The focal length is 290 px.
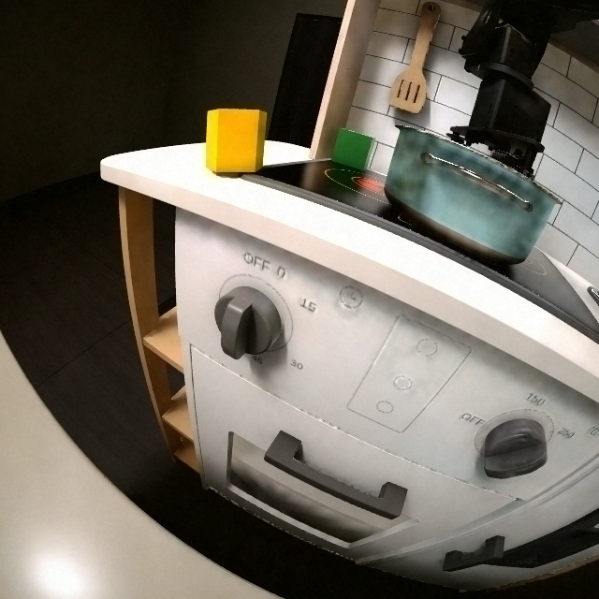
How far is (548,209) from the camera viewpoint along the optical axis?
0.117 metres

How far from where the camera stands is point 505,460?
118 millimetres

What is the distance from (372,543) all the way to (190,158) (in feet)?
1.566

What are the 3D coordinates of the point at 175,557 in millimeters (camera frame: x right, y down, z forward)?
(-62, 128, 97)

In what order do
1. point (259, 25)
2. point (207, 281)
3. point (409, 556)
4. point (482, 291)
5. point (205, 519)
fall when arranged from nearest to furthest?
point (482, 291) < point (207, 281) < point (409, 556) < point (205, 519) < point (259, 25)

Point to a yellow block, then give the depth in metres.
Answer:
[226, 127], 0.150 metres

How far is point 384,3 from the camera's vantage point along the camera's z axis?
0.723 feet

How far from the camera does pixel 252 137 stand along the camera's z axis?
0.157 metres

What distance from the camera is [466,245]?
0.135 m

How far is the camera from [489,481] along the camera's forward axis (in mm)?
154

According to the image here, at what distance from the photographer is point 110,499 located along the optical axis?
0.109 m

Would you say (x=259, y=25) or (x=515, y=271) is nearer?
(x=515, y=271)

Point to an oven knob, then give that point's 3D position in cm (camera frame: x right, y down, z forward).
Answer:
(521, 449), at (12.4, 8.4, 11.5)

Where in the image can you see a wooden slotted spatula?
[423,36]

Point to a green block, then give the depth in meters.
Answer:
[350,144], 0.279 meters

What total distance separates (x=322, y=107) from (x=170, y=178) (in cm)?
19.7

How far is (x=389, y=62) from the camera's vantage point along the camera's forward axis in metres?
0.263

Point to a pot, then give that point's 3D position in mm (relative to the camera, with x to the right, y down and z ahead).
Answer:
(462, 207), at (81, -46, 126)

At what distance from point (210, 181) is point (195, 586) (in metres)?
0.218

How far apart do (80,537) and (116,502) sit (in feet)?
0.105

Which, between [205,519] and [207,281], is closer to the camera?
[207,281]

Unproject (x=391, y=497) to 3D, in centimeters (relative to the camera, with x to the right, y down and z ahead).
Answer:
(7.3, 15.6, 18.7)
